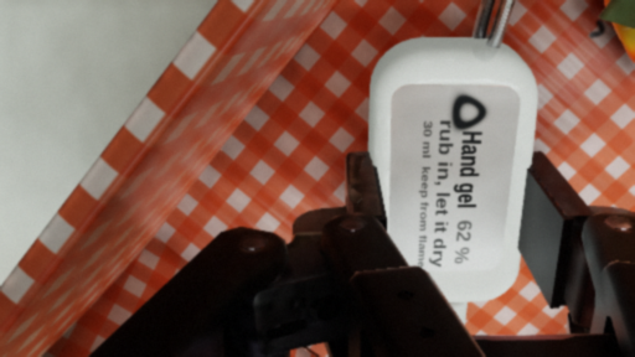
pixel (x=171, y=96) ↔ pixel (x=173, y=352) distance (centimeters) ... 3.5
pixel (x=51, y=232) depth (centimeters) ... 9.2
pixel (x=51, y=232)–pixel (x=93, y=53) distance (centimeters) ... 10.1
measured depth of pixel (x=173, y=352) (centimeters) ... 9.4
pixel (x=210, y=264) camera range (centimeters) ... 11.5
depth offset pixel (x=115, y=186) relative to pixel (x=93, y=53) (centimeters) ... -9.3
